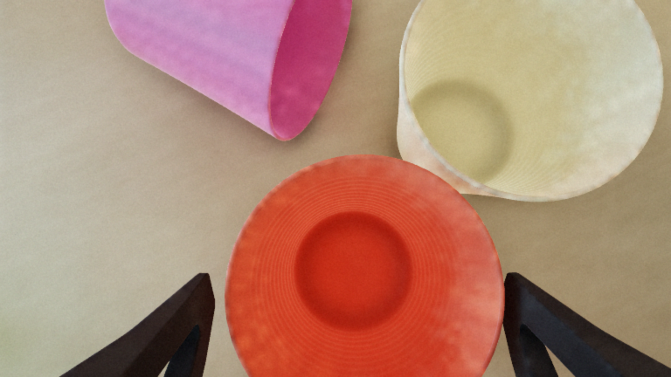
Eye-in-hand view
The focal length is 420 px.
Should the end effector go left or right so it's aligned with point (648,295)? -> Right
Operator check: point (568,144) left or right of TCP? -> Right
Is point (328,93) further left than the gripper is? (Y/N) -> Y
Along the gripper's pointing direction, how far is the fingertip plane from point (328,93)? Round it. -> 11 cm
